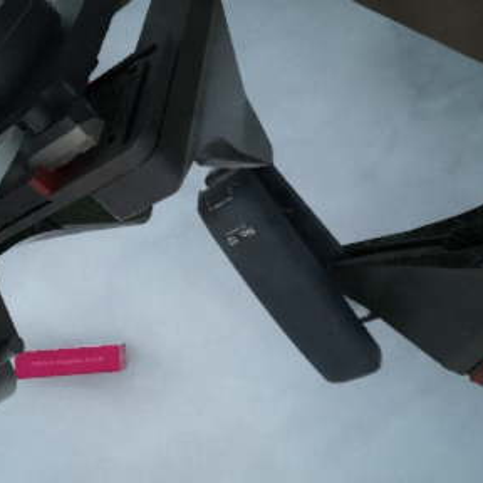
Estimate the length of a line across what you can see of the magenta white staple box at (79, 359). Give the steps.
Real size ≈ 6.9 cm
Opposite edges: (15, 365), (125, 356)
Size in pixels = √((125 - 15)² + (365 - 356)²) = 110 px
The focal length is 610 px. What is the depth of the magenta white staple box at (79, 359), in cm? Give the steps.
Distance from the camera = focal length · real size / size in pixels = 610 · 6.9 / 110 = 38.3 cm
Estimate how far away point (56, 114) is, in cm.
14.9
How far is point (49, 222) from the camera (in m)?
0.24
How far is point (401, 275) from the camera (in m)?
0.29
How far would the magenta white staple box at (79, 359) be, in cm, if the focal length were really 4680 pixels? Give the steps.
Distance from the camera = focal length · real size / size in pixels = 4680 · 6.9 / 110 = 293.6 cm
